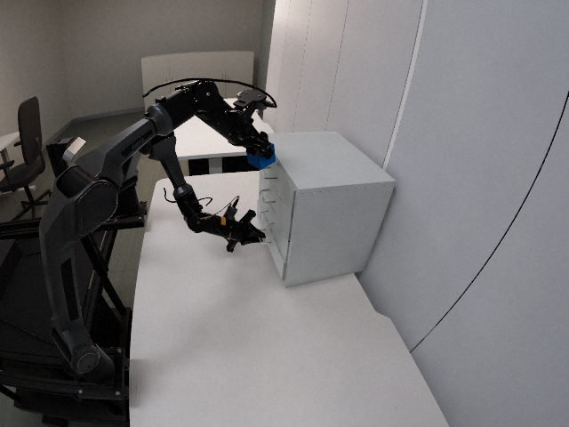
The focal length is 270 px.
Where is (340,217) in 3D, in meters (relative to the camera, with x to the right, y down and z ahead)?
(0.137, 0.010, 0.659)

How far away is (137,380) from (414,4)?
1.124 meters

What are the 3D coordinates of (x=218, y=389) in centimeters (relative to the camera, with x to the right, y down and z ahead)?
(-14.8, 39.3, 50.8)

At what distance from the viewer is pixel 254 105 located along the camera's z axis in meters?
0.520

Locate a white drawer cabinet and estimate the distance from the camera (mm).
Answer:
[325, 237], 685 mm

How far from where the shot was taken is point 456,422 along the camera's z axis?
412 millimetres

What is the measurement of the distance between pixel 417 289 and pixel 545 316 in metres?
0.342

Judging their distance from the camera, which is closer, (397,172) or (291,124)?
(397,172)

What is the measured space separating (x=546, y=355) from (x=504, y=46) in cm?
53.2

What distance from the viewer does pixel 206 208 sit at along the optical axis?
1.044 meters

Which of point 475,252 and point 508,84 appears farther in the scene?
point 475,252

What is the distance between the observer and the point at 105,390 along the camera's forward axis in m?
0.390

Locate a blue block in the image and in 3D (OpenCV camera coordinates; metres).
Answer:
(254, 159), at (-0.068, -0.123, 0.613)

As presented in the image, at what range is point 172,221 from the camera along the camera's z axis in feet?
3.149

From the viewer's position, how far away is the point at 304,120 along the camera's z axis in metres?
1.254

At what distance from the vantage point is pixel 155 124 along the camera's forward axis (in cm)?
36.6

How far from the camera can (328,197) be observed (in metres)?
0.609

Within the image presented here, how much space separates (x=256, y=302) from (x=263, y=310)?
0.115 feet

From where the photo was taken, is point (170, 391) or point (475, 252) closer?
point (475, 252)
